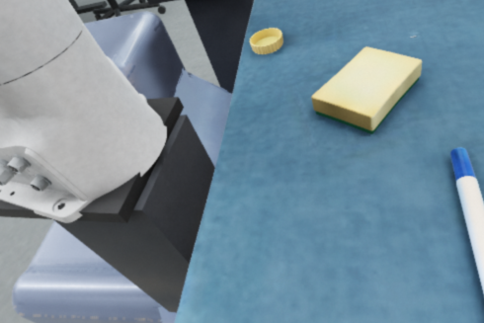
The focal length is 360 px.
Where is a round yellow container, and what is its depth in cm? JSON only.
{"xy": [268, 38], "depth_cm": 52.0}
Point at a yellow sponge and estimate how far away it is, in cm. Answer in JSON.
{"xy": [386, 81], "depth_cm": 35.8}
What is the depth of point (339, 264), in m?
0.271
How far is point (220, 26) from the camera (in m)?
0.759
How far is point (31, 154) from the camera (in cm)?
31.2
